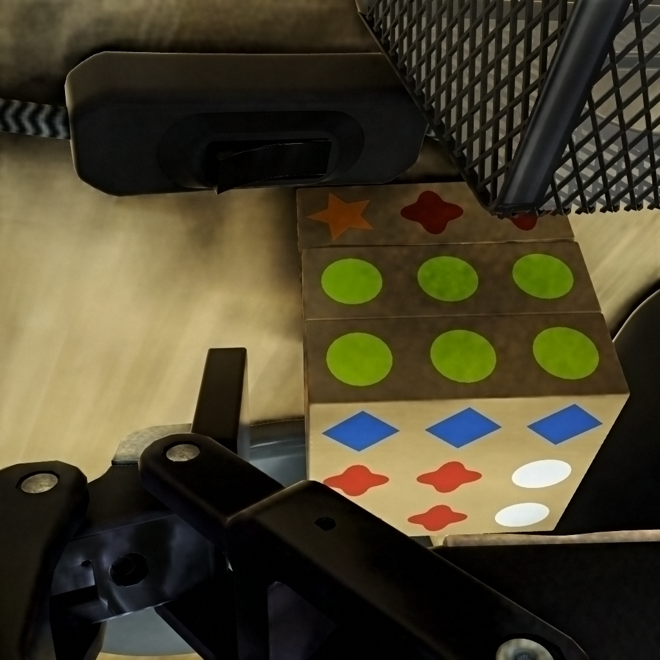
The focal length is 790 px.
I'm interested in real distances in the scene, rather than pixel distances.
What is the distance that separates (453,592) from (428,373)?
62mm

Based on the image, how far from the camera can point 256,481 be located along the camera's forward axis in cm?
10.3

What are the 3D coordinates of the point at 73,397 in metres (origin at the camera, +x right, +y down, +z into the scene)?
(-0.065, 0.017, 0.201)

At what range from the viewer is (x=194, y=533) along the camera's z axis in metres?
0.112

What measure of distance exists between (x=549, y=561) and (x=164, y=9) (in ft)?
0.348

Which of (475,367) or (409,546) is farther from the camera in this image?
(475,367)

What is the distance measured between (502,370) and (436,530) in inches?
2.08

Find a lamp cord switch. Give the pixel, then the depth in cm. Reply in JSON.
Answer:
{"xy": [334, 113], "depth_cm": 13.8}

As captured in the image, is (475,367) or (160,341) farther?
(160,341)

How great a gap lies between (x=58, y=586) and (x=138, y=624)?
197mm

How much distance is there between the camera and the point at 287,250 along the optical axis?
7.26 inches

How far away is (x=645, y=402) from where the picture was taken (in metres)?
0.230

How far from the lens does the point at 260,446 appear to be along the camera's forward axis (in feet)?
0.748

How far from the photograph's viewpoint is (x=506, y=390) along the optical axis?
0.136 m

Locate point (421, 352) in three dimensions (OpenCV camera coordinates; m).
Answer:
(0.016, 0.004, 0.140)

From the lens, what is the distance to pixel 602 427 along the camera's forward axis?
0.144 m

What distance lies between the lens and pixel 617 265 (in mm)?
226

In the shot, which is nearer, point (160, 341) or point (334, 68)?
point (334, 68)
